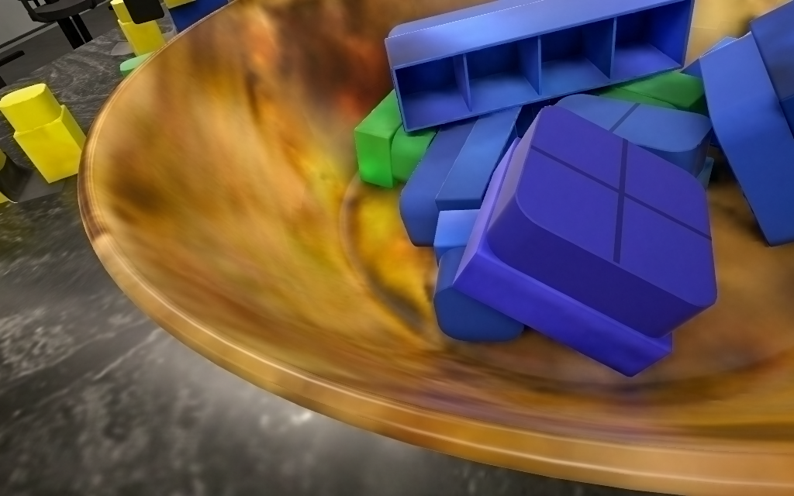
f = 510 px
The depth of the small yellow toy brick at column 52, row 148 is 0.345 meters.
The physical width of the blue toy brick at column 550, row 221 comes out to 0.072 meters.
